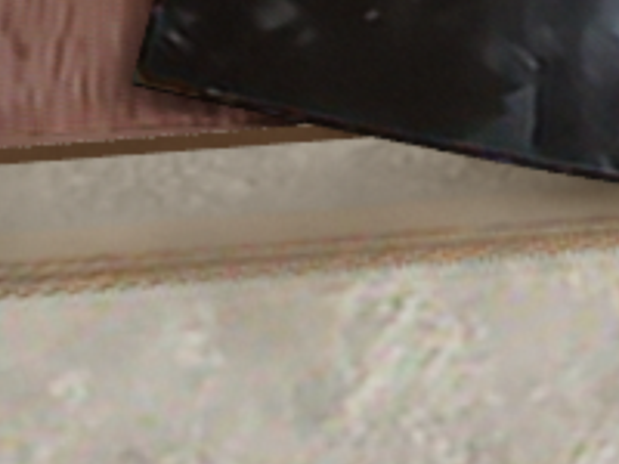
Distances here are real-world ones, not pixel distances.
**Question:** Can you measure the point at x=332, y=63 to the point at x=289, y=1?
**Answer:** 2 cm

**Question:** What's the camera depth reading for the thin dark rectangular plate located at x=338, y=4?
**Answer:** 88 cm

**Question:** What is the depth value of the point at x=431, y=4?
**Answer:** 88 cm

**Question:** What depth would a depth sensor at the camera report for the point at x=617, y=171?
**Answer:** 85 cm

